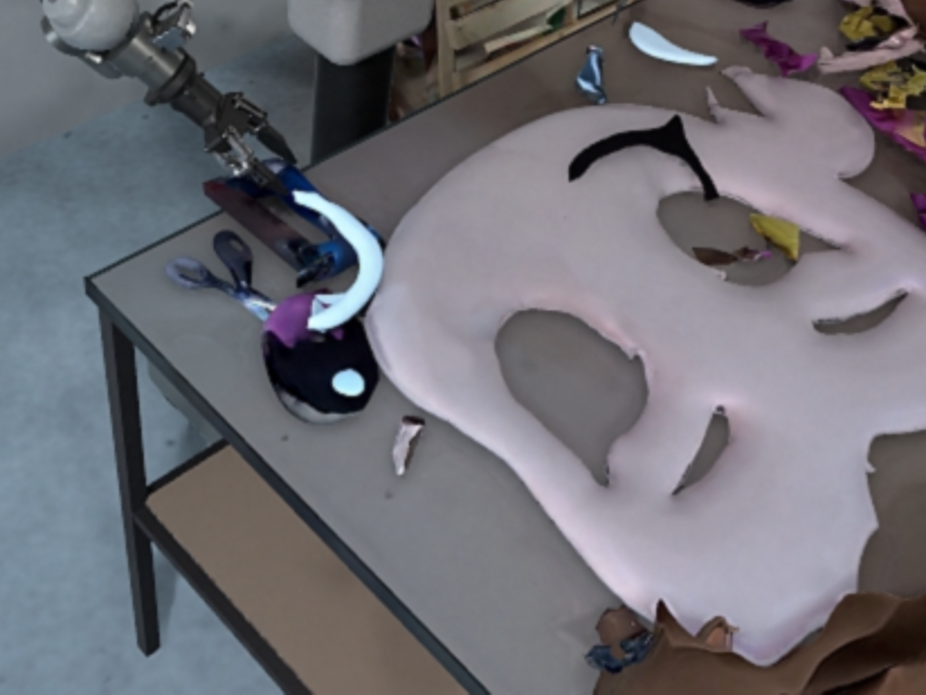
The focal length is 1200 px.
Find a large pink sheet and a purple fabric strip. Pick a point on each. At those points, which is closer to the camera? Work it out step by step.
Large pink sheet: at (446, 253), depth ≈ 159.6 cm
Purple fabric strip: at (767, 41), depth ≈ 199.6 cm
Compare the depths: 159.6 < 199.6
Closer: large pink sheet
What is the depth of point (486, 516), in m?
1.356
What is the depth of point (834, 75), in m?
2.052
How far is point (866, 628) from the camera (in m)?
1.247
